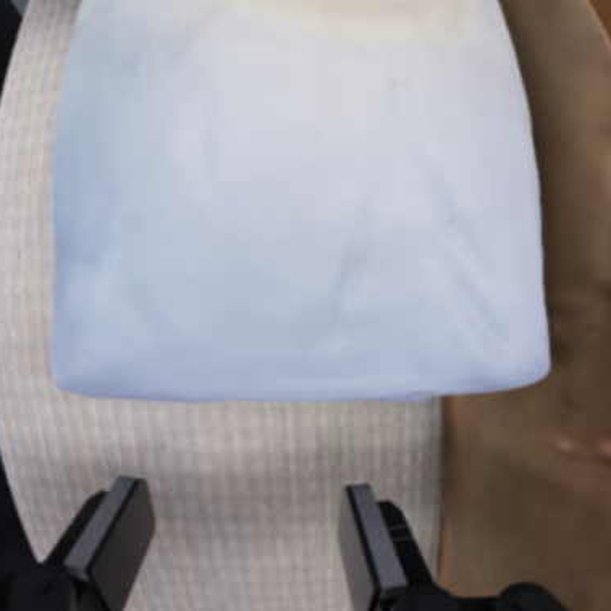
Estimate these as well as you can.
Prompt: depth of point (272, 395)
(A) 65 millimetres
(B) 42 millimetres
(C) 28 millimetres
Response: A

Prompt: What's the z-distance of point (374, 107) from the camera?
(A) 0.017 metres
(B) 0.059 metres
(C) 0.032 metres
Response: B

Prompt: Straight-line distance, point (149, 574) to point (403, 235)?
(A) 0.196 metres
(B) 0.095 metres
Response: A

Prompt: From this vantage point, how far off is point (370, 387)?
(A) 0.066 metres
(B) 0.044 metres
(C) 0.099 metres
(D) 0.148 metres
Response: A

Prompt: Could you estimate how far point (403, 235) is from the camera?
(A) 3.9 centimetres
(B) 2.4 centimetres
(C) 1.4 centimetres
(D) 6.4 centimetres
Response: D

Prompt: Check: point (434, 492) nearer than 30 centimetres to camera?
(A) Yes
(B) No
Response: A

